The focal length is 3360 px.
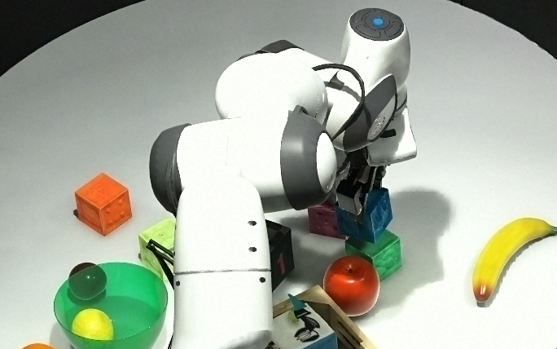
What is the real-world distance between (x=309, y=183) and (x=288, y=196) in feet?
0.10

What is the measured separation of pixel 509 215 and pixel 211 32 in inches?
23.82

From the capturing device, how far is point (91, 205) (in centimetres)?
466.2

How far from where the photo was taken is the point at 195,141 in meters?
3.84

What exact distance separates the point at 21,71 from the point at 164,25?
0.747ft

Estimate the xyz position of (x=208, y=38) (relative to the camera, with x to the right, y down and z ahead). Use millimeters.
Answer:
(-105, -201, 4984)

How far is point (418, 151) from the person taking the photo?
476.4 cm

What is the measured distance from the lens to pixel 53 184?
477.0 centimetres

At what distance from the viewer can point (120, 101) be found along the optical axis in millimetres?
4893

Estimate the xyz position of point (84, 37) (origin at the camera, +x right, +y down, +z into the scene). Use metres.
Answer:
(-0.290, -0.203, 5.007)

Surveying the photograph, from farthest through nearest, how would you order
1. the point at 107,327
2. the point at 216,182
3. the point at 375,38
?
1. the point at 107,327
2. the point at 375,38
3. the point at 216,182

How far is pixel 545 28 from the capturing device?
17.069 ft

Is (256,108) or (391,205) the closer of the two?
(256,108)

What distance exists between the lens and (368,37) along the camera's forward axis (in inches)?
165.52

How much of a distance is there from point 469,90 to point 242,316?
1.20 m

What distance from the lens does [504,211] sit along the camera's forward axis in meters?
4.66

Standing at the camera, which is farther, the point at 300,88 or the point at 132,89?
the point at 132,89
